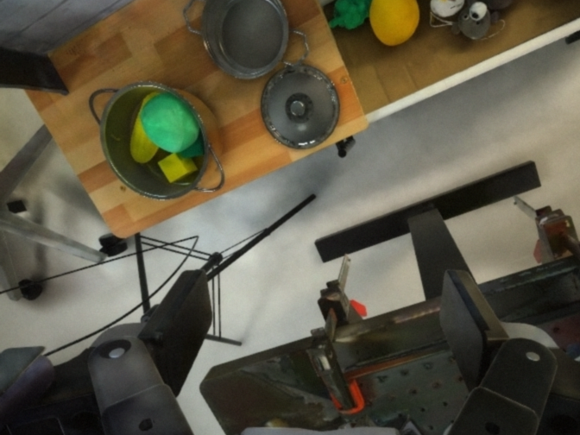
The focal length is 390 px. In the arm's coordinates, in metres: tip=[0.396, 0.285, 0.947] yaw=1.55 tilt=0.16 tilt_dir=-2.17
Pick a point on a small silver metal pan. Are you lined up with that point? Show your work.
Small silver metal pan: at (246, 39)
Spot straight below the gripper: (378, 131)
Offset right in the picture ~ -0.150 m
Offset up in the picture ~ 0.137 m
Picture right, in the arm's axes = (cos(yaw), sin(yaw)) = (cos(1.55), sin(1.55)) = (0.021, 1.000)
Picture up, in the arm's axes = (-sin(yaw), cos(yaw)) = (-1.000, 0.021)
Move = offset right * picture right + offset up * picture up = -0.150 * (0.021, 1.000) + 0.137 * (-1.000, 0.021) = (-0.140, -0.147) m
Goal = tip + move = (0.396, 0.285) + (-0.140, -0.147) = (0.256, 0.138) m
Length of the move = sqrt((-0.140)**2 + (-0.147)**2) = 0.203 m
Lined up (within 0.02 m)? 0.203 >= 0.02, so no
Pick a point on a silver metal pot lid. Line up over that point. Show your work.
Silver metal pot lid: at (314, 114)
Spot straight below the gripper: (378, 131)
Offset right in the picture ~ -0.068 m
Offset up in the picture ~ 0.053 m
Picture right, in the arm's axes = (cos(yaw), sin(yaw)) = (cos(1.55), sin(1.55)) = (0.021, 1.000)
Picture up, in the arm's axes = (-sin(yaw), cos(yaw)) = (-1.000, 0.021)
Move = offset right * picture right + offset up * picture up = -0.068 * (0.021, 1.000) + 0.053 * (-1.000, 0.021) = (-0.054, -0.067) m
Goal = tip + move = (0.396, 0.285) + (-0.054, -0.067) = (0.342, 0.218) m
Length of the move = sqrt((-0.054)**2 + (-0.067)**2) = 0.086 m
Lined up before the move (within 0.02 m)? 0.086 >= 0.02, so no
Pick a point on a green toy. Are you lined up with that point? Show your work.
Green toy: at (167, 133)
Spot straight below the gripper: (378, 131)
Offset right in the picture ~ -0.220 m
Offset up in the picture ~ 0.033 m
Picture right, in the arm's axes = (cos(yaw), sin(yaw)) = (cos(1.55), sin(1.55)) = (0.021, 1.000)
Picture up, in the arm's axes = (-sin(yaw), cos(yaw)) = (-1.000, 0.021)
Move = offset right * picture right + offset up * picture up = -0.220 * (0.021, 1.000) + 0.033 * (-1.000, 0.021) = (-0.038, -0.219) m
Goal = tip + move = (0.396, 0.285) + (-0.038, -0.219) = (0.358, 0.066) m
Length of the move = sqrt((-0.038)**2 + (-0.219)**2) = 0.222 m
Lined up (within 0.02 m)? 0.222 >= 0.02, so no
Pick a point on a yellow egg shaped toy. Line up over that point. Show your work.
Yellow egg shaped toy: at (392, 24)
Spot straight below the gripper: (378, 131)
Offset right in the picture ~ 0.021 m
Offset up in the picture ~ 0.156 m
Picture right, in the arm's axes = (cos(yaw), sin(yaw)) = (cos(1.55), sin(1.55)) = (0.021, 1.000)
Picture up, in the arm's axes = (-sin(yaw), cos(yaw)) = (-1.000, 0.021)
Move = offset right * picture right + offset up * picture up = 0.021 * (0.021, 1.000) + 0.156 * (-1.000, 0.021) = (-0.156, 0.024) m
Goal = tip + move = (0.396, 0.285) + (-0.156, 0.024) = (0.240, 0.309) m
Length of the move = sqrt((-0.156)**2 + 0.024**2) = 0.158 m
Lined up before the move (within 0.02 m)? 0.158 >= 0.02, so no
